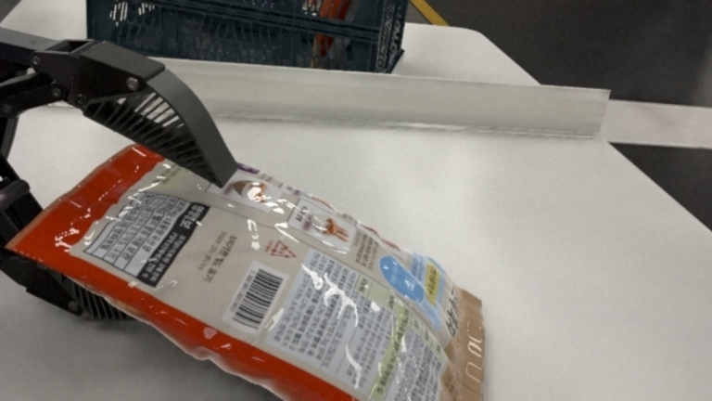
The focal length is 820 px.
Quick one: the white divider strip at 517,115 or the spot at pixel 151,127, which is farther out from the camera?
The white divider strip at 517,115.

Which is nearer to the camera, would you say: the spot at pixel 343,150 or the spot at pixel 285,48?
The spot at pixel 343,150.

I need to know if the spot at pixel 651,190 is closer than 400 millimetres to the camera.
No.

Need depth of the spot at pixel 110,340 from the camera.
406 millimetres.

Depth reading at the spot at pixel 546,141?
766 millimetres.

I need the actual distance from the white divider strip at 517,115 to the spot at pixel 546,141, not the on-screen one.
37 millimetres.

